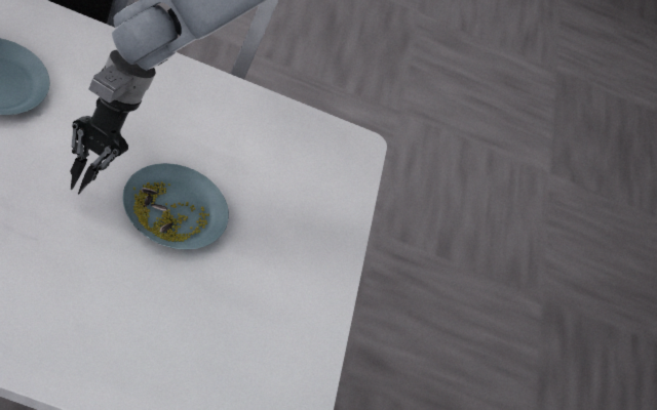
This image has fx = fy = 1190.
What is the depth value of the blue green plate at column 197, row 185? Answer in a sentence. The depth at the blue green plate at column 197, row 185 is 207 cm.
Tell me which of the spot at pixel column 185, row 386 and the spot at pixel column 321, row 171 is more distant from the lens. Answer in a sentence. In this photo, of the spot at pixel column 185, row 386 and the spot at pixel column 321, row 171, the more distant one is the spot at pixel column 321, row 171.
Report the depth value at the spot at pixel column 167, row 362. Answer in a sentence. The camera sees the spot at pixel column 167, row 362 at a depth of 183 cm.
